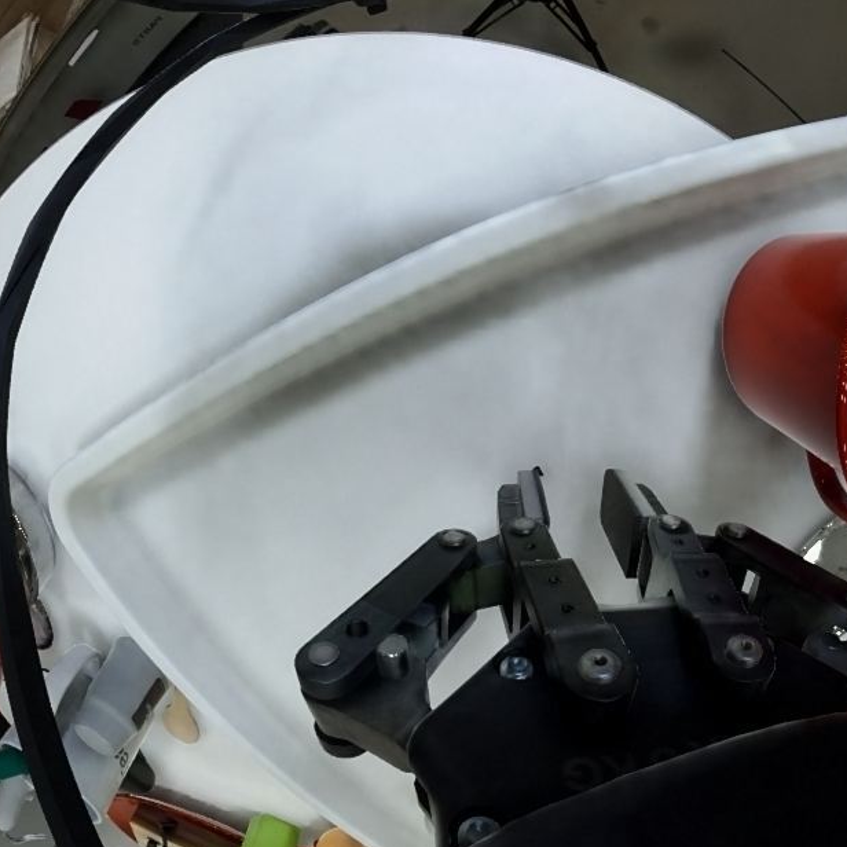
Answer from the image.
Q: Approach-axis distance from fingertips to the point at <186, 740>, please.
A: About 0.6 in.
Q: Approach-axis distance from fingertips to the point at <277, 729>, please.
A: About 0.4 in.
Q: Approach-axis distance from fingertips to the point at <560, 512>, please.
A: About 0.9 in.
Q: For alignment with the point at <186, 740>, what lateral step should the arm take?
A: 9.5 in to the left, approximately.
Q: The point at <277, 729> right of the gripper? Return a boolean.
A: False
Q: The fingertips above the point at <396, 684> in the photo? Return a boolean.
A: True.
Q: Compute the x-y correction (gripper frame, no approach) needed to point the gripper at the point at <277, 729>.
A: You'd move 6.0 in to the left and 6.7 in down.
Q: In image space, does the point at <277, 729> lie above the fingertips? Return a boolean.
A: False.
